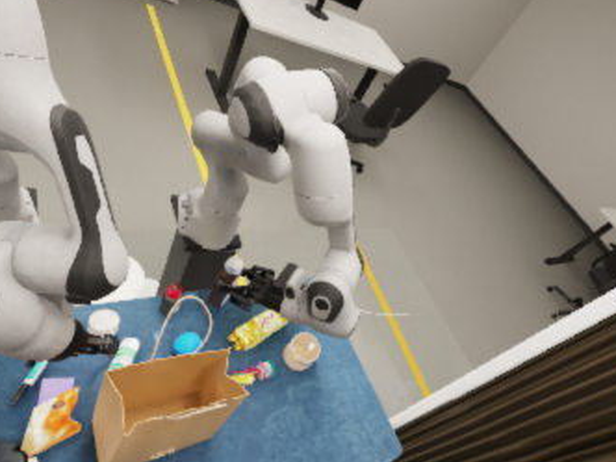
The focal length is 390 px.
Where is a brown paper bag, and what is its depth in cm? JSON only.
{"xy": [128, 407], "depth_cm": 80.6}
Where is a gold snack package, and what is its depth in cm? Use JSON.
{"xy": [242, 334], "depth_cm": 100.3}
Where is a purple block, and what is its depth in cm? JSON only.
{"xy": [56, 385], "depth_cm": 75.1}
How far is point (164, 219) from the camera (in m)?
2.049
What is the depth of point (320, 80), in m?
0.678
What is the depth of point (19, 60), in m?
0.433
